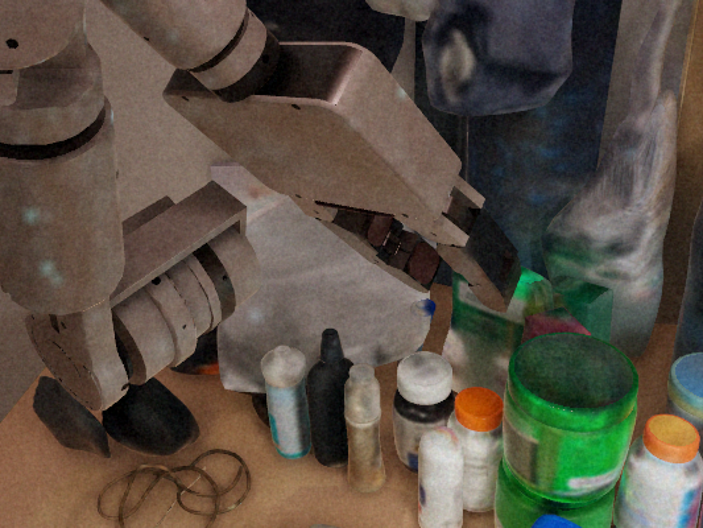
The real-world distance between the white rounded cylinder @ (434, 498) and the green jar @ (575, 386) is approximately 6.4 inches.
Measured from the camera, pixel (149, 252) is 21.1 inches away.
Between the white rounded cylinder @ (434, 498) and the translucent plastic bag @ (616, 223), the object deeper in the scene is the translucent plastic bag.
